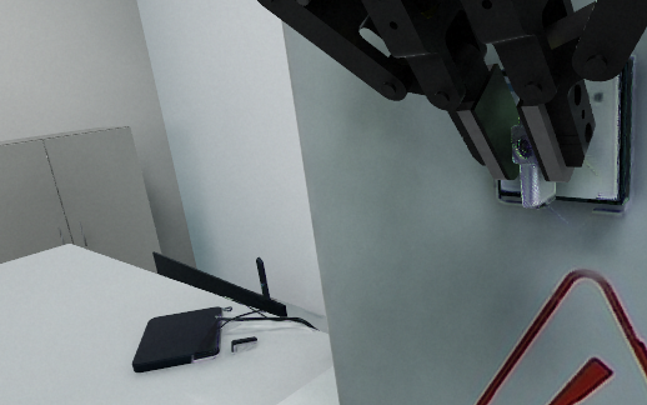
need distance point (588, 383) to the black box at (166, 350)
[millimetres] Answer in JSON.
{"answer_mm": 716}

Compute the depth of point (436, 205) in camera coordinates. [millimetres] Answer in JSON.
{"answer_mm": 235}

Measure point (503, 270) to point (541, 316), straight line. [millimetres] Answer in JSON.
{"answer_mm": 26}

